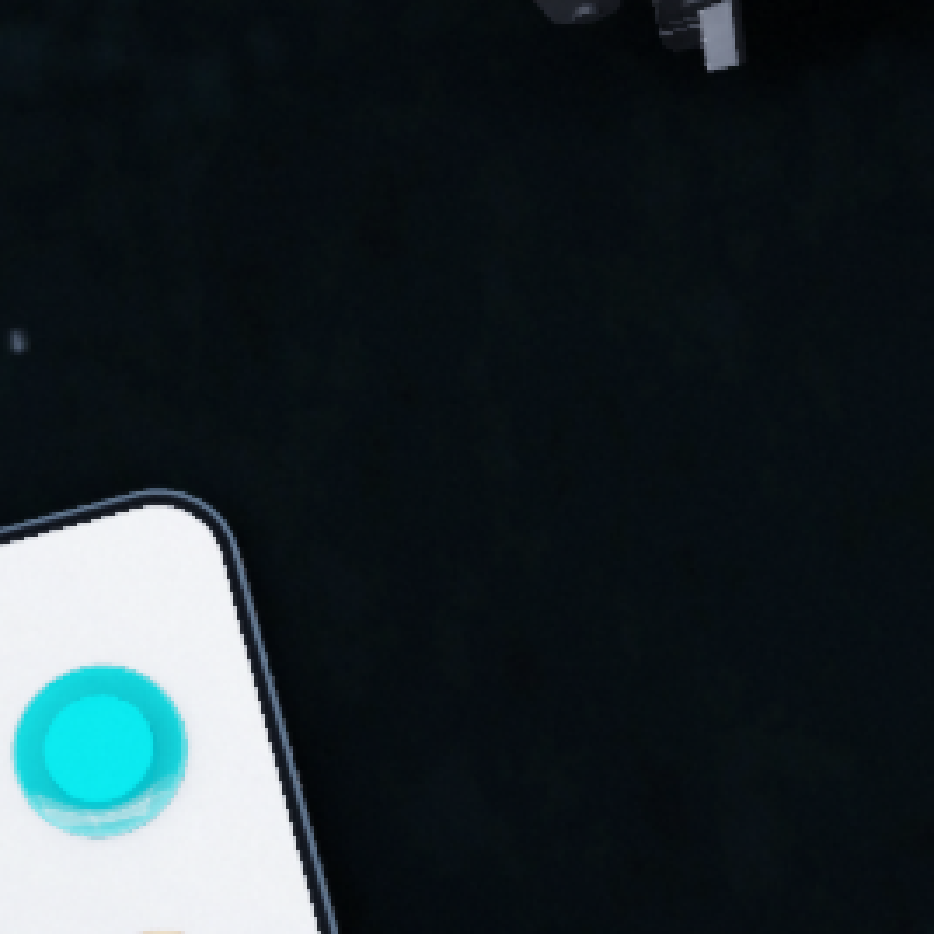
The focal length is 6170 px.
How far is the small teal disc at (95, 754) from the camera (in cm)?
101.1
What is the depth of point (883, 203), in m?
1.079
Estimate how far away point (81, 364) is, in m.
1.071
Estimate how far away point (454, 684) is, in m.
1.052
